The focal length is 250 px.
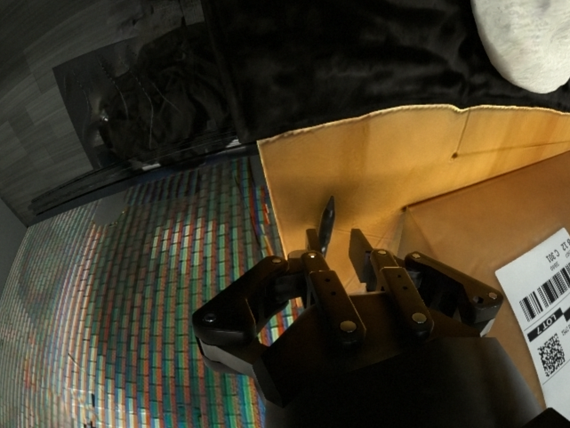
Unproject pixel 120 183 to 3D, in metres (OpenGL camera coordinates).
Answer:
(-0.799, 0.152, -1.032)

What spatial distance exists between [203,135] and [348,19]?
1011 millimetres

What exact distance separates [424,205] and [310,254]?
0.121 metres

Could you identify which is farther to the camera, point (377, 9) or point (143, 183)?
point (143, 183)

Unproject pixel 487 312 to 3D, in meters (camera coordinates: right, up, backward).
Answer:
(0.085, -0.040, -0.074)

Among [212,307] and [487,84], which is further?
[487,84]

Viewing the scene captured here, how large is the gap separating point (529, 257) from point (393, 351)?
0.164 m

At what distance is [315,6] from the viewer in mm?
80

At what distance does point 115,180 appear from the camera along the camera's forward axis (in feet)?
3.385

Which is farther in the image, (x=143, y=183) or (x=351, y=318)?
(x=143, y=183)

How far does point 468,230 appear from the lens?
15.8cm

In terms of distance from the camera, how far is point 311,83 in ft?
0.354

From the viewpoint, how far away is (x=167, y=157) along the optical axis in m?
1.030

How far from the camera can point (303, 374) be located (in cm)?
6.0

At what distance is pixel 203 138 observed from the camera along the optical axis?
0.977 m

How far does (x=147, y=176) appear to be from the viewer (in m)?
1.020

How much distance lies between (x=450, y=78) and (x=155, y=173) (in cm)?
114.4
